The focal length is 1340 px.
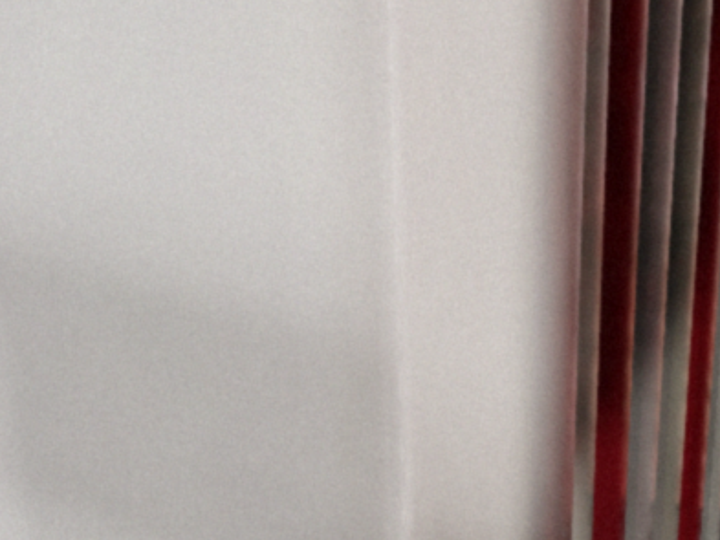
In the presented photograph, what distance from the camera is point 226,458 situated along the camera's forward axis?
11.6cm

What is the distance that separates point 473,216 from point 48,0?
0.175ft

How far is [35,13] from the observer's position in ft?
0.36

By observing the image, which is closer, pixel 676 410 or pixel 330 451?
pixel 330 451

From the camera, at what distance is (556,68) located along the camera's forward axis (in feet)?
0.21

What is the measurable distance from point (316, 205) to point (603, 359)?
0.165ft

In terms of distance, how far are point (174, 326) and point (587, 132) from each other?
0.04 metres

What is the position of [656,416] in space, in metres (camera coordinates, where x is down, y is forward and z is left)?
(0.017, 0.152, -0.034)

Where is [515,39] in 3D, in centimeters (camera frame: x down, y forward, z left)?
(-1.1, 6.3, -0.7)

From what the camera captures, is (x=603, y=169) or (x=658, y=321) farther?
(x=658, y=321)

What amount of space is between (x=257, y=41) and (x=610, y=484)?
7.1 cm

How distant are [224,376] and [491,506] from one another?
42mm

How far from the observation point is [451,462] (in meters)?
0.07

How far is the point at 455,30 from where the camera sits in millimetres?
65

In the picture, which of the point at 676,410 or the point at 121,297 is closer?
the point at 121,297

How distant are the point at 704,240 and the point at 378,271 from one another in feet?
0.24

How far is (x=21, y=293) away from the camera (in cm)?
12.4

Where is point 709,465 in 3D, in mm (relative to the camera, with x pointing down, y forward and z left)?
(27, 179, -47)

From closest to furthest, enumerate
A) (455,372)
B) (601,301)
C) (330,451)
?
(455,372)
(330,451)
(601,301)

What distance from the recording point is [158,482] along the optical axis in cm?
12.2

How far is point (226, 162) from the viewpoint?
103mm

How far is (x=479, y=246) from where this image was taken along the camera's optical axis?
0.225ft

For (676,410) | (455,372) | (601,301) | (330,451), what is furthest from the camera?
(676,410)
